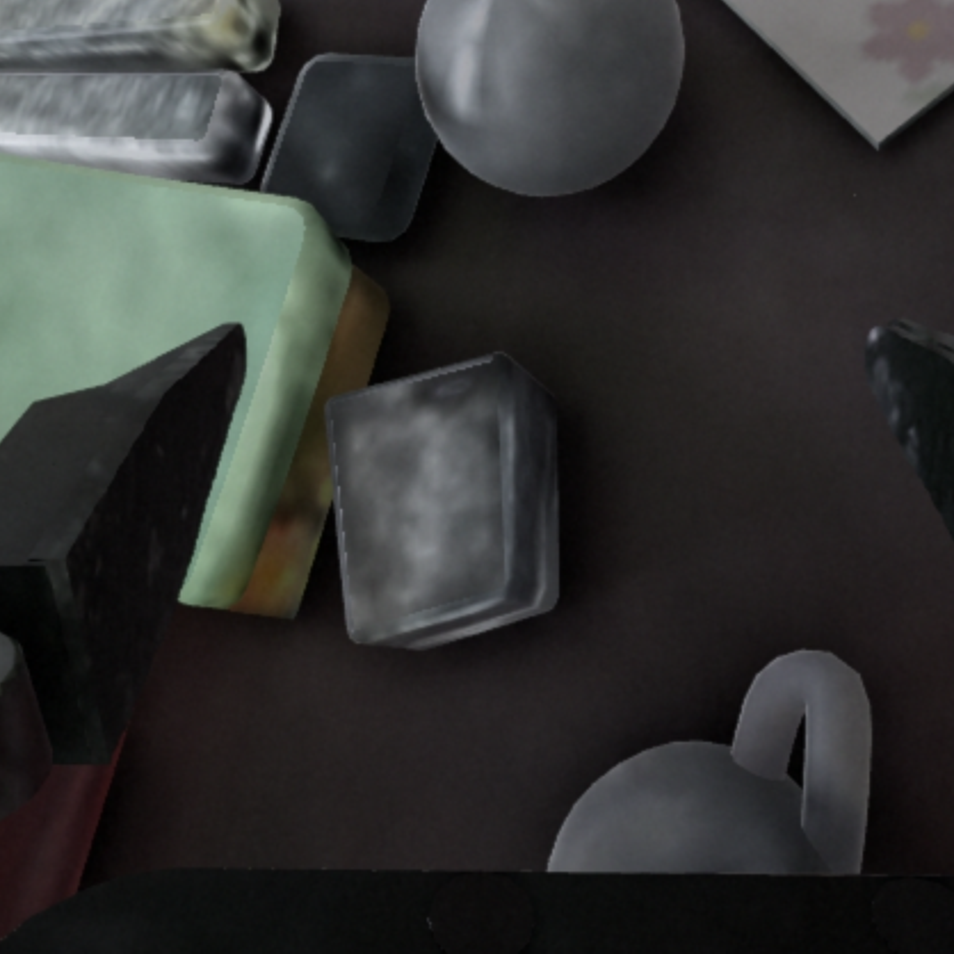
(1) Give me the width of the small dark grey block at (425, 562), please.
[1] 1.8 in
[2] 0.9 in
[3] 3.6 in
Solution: 1
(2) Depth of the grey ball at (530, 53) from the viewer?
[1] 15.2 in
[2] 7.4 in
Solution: 2
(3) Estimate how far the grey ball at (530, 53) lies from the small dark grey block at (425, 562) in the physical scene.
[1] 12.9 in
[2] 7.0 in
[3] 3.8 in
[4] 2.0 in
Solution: 3
